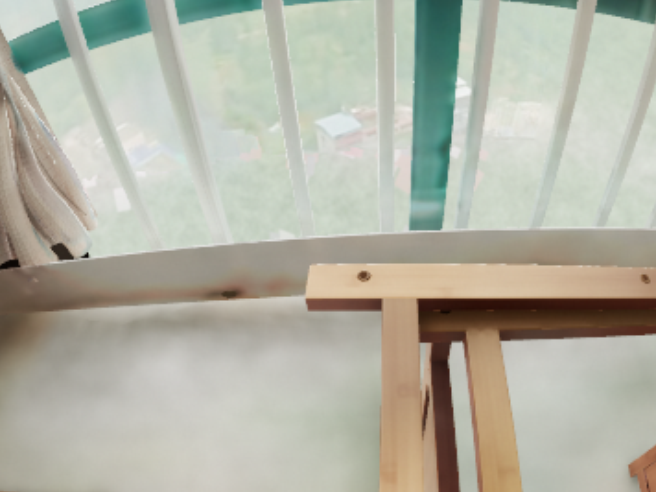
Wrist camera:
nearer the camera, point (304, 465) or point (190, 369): point (304, 465)
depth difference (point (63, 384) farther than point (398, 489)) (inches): 18.1
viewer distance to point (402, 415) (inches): 6.0
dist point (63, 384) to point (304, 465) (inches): 16.3
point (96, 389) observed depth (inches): 22.9
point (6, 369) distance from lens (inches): 24.6
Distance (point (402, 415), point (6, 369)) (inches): 30.7
